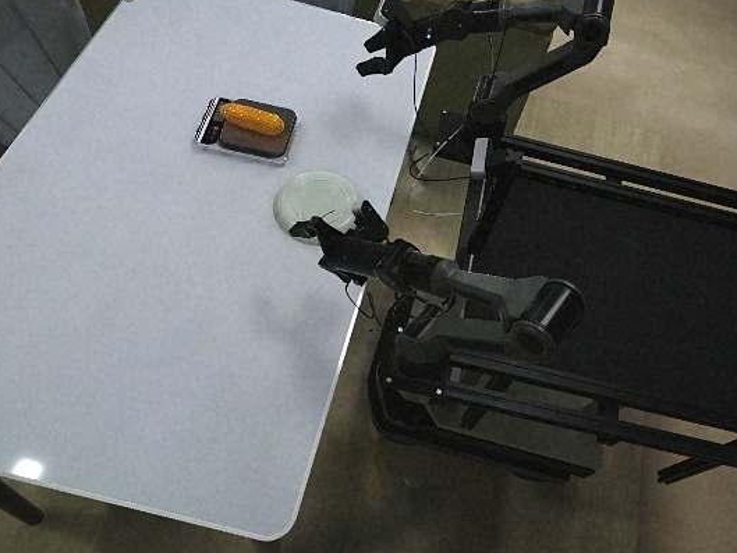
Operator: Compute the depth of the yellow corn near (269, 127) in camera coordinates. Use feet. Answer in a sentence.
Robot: The distance between the camera and the yellow corn near (269, 127) comes out to 4.1 feet.
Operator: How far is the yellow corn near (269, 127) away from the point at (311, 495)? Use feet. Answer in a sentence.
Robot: distance from the yellow corn near (269, 127) to the point at (311, 495) is roughly 3.4 feet
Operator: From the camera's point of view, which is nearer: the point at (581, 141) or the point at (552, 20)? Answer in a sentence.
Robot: In the comparison between the point at (581, 141) and the point at (552, 20), the closer to the camera is the point at (552, 20).
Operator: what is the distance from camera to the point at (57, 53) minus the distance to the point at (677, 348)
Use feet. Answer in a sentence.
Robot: How much farther the point at (57, 53) is than the point at (677, 348) from the camera: 1.5 feet.
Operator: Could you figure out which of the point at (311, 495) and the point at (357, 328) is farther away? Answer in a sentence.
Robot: Given the point at (311, 495) and the point at (357, 328), the farther one from the lens is the point at (357, 328).
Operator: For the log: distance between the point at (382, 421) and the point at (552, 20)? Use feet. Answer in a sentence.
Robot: The direct distance between the point at (382, 421) and the point at (552, 20) works out to 3.7 feet.
